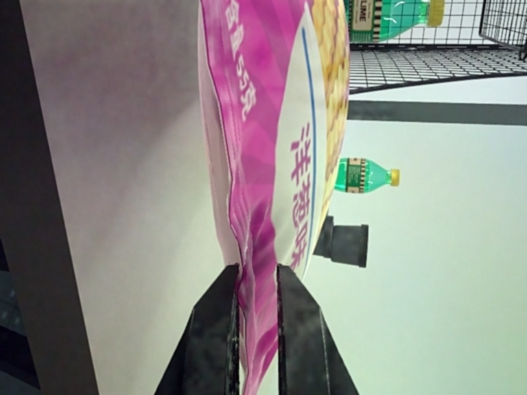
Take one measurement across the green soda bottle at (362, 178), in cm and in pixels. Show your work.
Real size ≈ 6.0 cm
Edges: (361, 193), (364, 158)
Size in the image = √((364 − 361)² + (193 − 158)²) = 35 px
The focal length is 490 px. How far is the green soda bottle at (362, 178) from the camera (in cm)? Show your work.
Depth = focal length × real size / size in the image = 490 × 6.0 / 35 = 84.0 cm
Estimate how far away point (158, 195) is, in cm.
22.2
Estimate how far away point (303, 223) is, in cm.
13.6
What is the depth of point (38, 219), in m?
0.154
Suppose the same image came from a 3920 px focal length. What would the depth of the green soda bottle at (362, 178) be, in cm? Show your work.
Depth = focal length × real size / size in the image = 3920 × 6.0 / 35 = 672.0 cm
